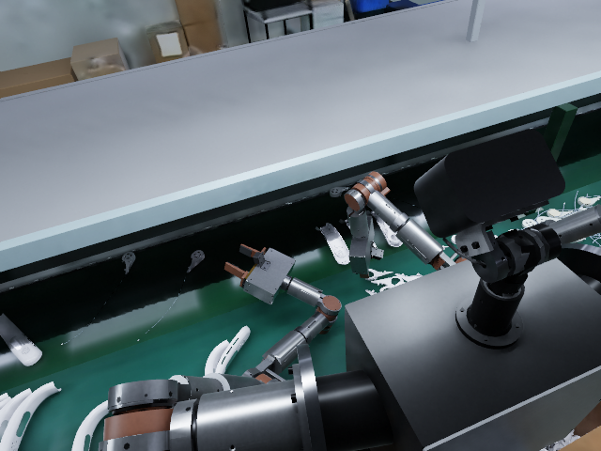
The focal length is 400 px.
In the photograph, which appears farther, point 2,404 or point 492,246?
point 2,404

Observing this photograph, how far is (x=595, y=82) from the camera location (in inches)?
44.65

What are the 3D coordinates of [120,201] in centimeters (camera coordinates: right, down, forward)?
(-40.9, -5.4, 91.0)

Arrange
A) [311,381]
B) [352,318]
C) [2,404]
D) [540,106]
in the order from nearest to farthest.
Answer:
[311,381], [352,318], [2,404], [540,106]

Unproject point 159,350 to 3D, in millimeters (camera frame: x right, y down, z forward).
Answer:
(-399, 354, 1131)

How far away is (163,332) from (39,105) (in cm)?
87.1

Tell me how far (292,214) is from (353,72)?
54.8 cm

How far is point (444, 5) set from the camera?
1.730 metres

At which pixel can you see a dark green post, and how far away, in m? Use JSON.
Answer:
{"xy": [557, 130], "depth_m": 1.161}

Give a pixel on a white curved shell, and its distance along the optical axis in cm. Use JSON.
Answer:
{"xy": [84, 444], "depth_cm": 92.6}

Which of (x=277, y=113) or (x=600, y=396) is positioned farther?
(x=277, y=113)

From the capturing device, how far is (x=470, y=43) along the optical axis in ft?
4.570

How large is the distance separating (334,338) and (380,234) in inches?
17.90

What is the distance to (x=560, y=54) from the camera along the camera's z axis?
4.137 feet

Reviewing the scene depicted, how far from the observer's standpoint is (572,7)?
1.560 metres

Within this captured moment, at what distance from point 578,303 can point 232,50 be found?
4.807 feet

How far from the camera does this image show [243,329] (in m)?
1.099

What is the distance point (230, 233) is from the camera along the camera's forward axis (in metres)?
1.486

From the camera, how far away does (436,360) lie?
0.438 meters
